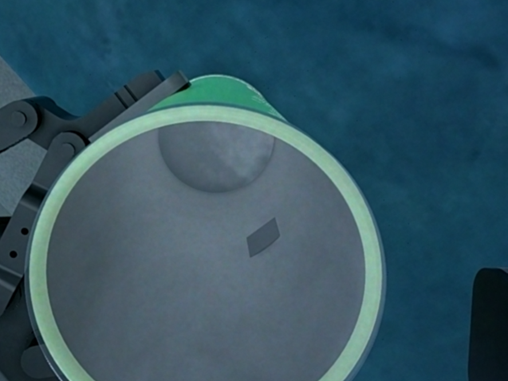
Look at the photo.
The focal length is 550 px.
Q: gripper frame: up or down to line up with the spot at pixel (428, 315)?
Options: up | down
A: down
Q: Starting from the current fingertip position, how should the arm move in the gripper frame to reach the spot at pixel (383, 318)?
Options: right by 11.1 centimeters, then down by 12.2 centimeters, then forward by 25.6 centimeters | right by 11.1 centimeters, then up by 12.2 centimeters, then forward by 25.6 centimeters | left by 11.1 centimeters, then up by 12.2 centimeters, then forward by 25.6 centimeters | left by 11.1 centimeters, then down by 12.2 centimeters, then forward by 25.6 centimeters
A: right by 11.1 centimeters, then down by 12.2 centimeters, then forward by 25.6 centimeters
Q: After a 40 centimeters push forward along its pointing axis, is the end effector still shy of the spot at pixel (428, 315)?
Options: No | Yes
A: No
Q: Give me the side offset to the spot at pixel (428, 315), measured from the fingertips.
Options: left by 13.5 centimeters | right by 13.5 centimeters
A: right by 13.5 centimeters
